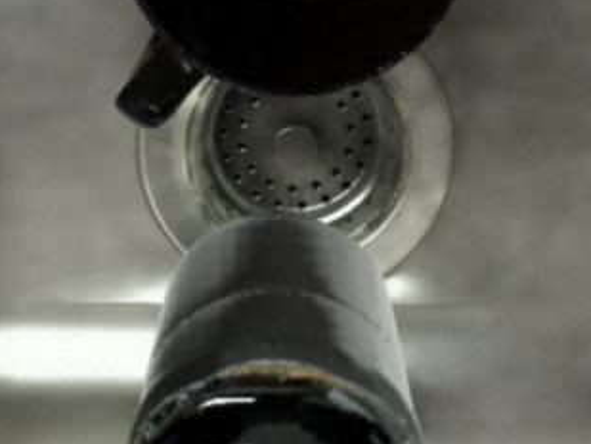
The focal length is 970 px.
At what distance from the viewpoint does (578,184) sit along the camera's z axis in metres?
0.368

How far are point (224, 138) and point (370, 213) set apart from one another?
0.065 metres

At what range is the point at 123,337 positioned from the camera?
38.3 cm

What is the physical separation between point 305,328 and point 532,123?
304 millimetres

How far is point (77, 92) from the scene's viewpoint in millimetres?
355

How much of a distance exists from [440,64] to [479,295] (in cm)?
9.3

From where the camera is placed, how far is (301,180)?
39.8 centimetres

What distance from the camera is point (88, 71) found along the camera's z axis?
1.155 ft

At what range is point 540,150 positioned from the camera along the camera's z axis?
14.31 inches

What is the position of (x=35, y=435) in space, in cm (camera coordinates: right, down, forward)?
(-10.0, 8.2, 36.7)

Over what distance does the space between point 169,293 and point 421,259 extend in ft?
0.975

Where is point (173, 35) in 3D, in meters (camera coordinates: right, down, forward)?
(-0.030, -0.046, 0.245)

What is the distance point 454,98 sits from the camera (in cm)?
35.8

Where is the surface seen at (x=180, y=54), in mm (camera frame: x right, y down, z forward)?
(-28, -41, 243)

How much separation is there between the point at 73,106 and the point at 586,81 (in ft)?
0.609

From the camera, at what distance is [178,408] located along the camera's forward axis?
0.068 m

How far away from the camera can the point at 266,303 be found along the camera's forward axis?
0.076m

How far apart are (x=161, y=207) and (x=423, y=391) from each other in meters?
0.125
